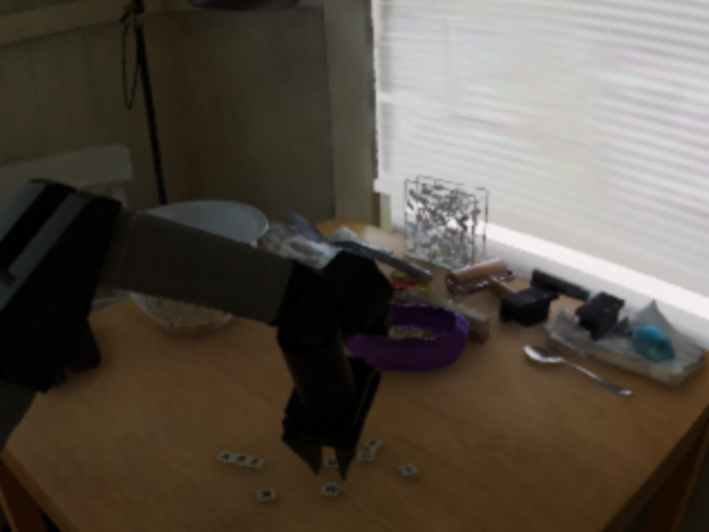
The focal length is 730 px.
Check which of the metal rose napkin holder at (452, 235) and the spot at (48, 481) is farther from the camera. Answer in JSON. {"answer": "metal rose napkin holder at (452, 235)"}
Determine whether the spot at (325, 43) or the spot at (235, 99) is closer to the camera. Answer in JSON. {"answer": "spot at (325, 43)"}
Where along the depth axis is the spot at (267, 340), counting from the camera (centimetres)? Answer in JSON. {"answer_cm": 111}
